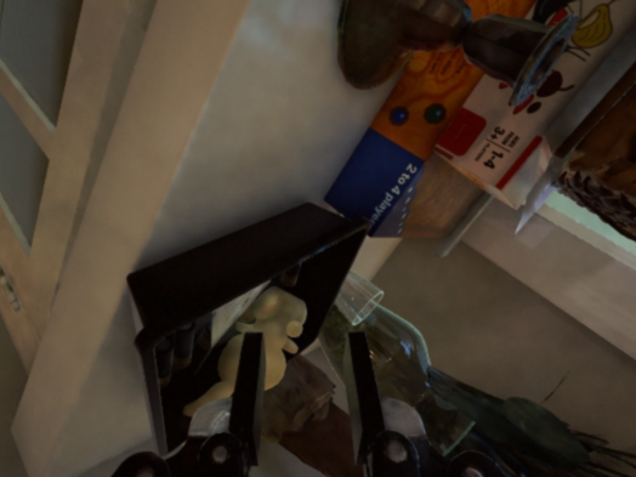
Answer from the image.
How far is the dark candle holder seen at <369, 49> in front of your fingers, counting only the direction they point?
Answer:
Roughly 12.9 cm
Question for the scene: gripper goes 27 cm ahead in its facing direction — is the spot at <539, 101> still beyond it?
Answer:
No
can u tell if the dark candle holder seen at <369, 49> is left or right of gripper
Answer:
Right
How far does the spot at <5, 421> sit to either side of the jaws?
Answer:
Left 25.6 cm
Is the spot at <334, 189> found on the right side of the jaws from the camera's view?
Answer:
Yes
The spot at <539, 101> sits on which side of the fingers, left or right?
Answer:
Right
How far must the jaws travel forward to reach the level of the spot at <334, 189>?
Answer:
Roughly 16.7 cm
